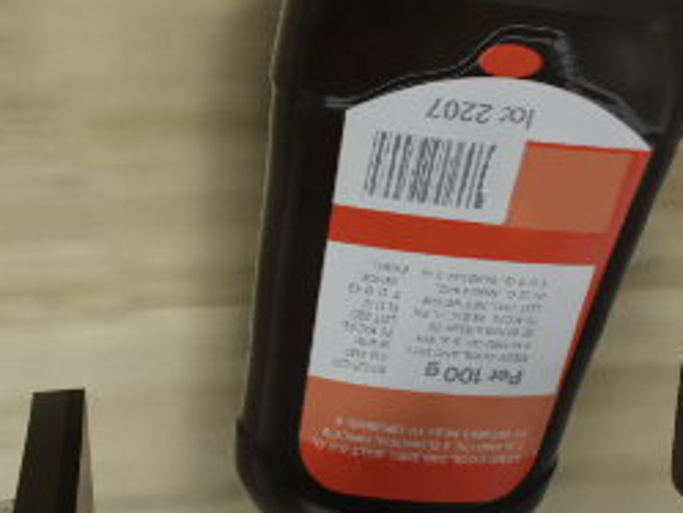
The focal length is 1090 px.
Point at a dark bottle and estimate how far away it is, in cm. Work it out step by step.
Position in the image: (377, 393)
Opposite edges: (261, 214), (625, 274)
Apparent span = sqrt((625 - 261)**2 + (274 - 214)**2) = 369 px
Real span ~ 7.2 cm
Distance = focal length * real span / apparent span = 1090 * 7.2 / 369 = 21.3 cm
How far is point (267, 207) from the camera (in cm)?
20.9
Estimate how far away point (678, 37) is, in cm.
18.9
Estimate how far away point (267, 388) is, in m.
0.22
